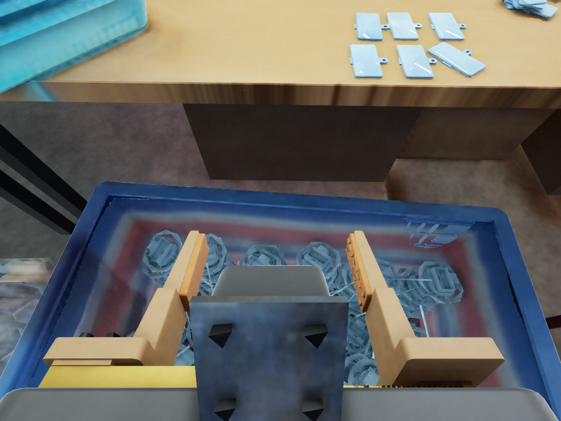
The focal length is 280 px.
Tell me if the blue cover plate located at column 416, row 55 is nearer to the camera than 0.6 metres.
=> Yes
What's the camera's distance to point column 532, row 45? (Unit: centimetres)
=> 27.7 centimetres
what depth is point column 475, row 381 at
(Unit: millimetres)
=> 88 millimetres
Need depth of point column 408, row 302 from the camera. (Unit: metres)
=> 0.735 metres
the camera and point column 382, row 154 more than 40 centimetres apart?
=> Yes
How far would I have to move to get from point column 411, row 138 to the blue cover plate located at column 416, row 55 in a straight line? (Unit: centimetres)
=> 90.9 centimetres
